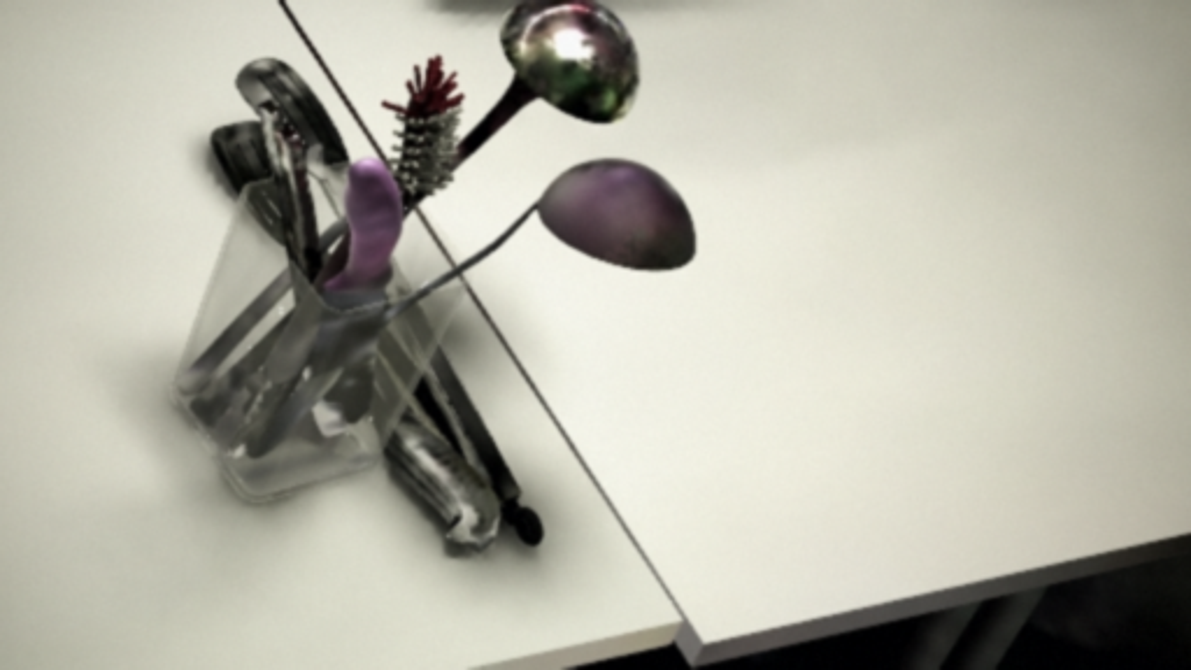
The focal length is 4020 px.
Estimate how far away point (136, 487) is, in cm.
224.8
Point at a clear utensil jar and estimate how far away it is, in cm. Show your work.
Position in the image: (277, 354)
Endpoints: (200, 303), (418, 382)
Size in pixels = sqrt((418 - 200)^2 + (382 - 303)^2) = 232 px
Real size: about 13.0 cm
Depth = focal length * real size / size in pixels = 4020 * 13.0 / 232 = 225.3 cm
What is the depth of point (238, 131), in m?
2.470
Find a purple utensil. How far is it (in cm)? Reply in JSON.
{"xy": [364, 284], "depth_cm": 214.2}
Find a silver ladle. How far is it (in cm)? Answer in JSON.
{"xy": [568, 47], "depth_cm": 222.5}
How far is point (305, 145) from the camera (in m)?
2.388
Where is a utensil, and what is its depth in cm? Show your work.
Position in the image: (436, 138)
Endpoints: (419, 67), (433, 195)
Size in pixels = sqrt((433 - 419)^2 + (195 - 67)^2) = 129 px
Real size: about 7.1 cm
Depth = focal length * real size / size in pixels = 4020 * 7.1 / 129 = 221.3 cm
